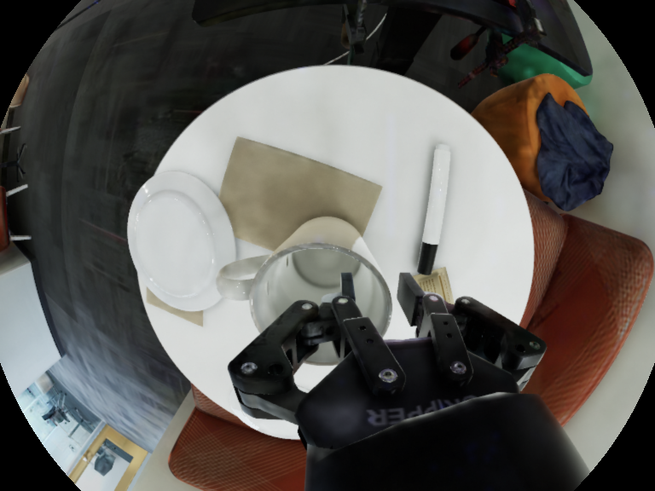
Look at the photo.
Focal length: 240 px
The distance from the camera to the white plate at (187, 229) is 24.7 cm.
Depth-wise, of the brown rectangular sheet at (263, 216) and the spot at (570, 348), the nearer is the brown rectangular sheet at (263, 216).
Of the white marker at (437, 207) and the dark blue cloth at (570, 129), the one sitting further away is the dark blue cloth.
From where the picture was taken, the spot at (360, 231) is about 25.3 cm away.
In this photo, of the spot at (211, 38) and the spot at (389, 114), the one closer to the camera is the spot at (389, 114).
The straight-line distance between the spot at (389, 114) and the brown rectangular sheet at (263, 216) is 17.4 cm.
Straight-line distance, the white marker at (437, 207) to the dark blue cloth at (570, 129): 67.6 cm.
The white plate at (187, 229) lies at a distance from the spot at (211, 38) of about 116.4 cm.
